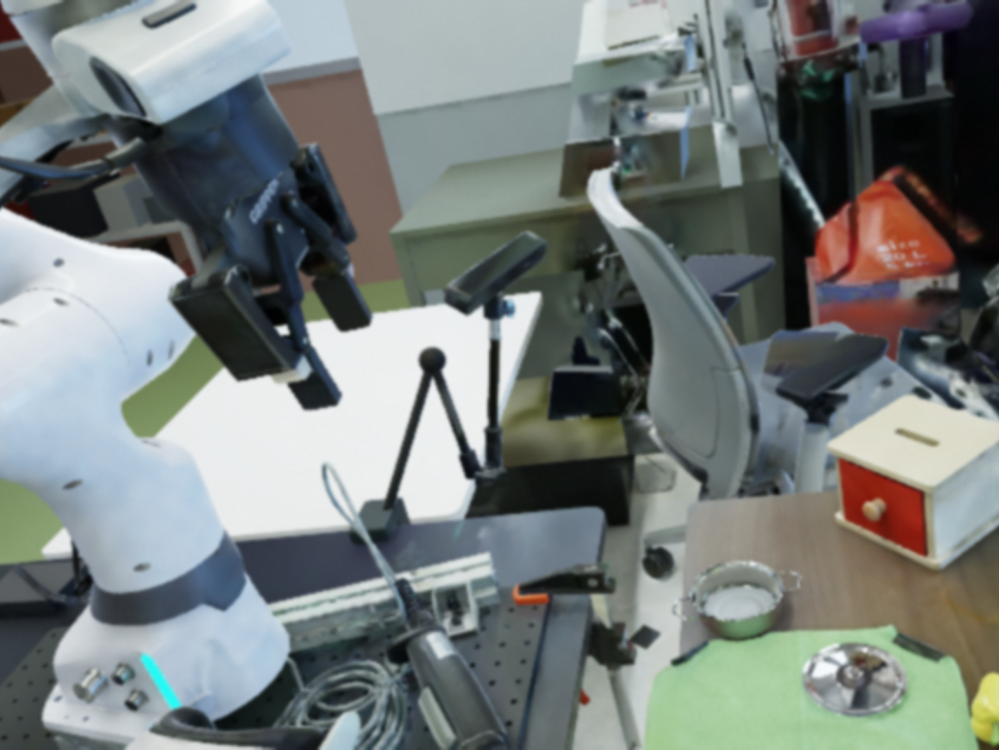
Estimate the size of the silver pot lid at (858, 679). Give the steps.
Real size ≈ 9.7 cm
Endpoints: (803, 679), (907, 679)
Apparent size = 907 - 803 = 104 px
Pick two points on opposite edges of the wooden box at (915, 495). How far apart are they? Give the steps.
Real size ≈ 18.5 cm
Endpoints: (898, 551), (944, 406)
Apparent size = √((944 - 898)² + (551 - 406)²) = 152 px
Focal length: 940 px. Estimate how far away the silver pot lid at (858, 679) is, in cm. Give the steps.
Distance from the camera = focal length × real size / apparent size = 940 × 9.7 / 104 = 87.7 cm
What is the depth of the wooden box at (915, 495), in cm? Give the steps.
Distance from the camera = focal length × real size / apparent size = 940 × 18.5 / 152 = 114.4 cm
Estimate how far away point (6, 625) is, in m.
1.136
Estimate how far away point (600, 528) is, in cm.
108.9
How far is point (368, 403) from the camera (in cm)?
164.7
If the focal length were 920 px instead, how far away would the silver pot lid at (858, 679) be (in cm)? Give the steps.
Distance from the camera = focal length × real size / apparent size = 920 × 9.7 / 104 = 85.8 cm
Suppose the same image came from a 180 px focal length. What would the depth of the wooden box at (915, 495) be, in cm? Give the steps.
Distance from the camera = focal length × real size / apparent size = 180 × 18.5 / 152 = 21.9 cm
